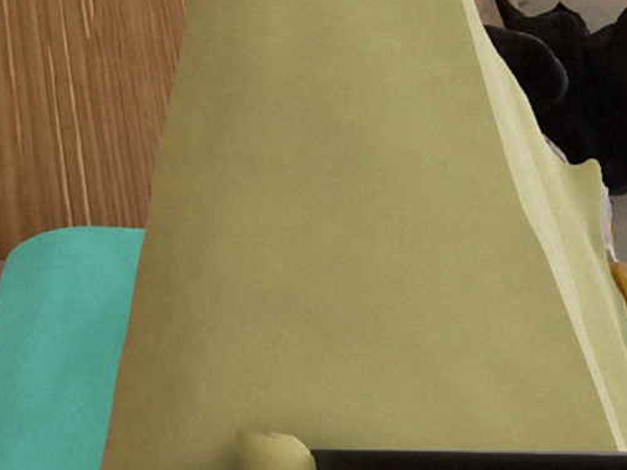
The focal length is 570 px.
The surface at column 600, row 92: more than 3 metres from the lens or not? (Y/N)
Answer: N
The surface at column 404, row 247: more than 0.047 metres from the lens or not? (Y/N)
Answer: Y
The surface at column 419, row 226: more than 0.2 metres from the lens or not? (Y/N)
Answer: N
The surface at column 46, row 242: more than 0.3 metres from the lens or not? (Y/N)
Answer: N
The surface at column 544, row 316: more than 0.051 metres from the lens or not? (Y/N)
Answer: Y
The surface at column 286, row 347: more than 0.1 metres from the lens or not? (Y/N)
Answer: N
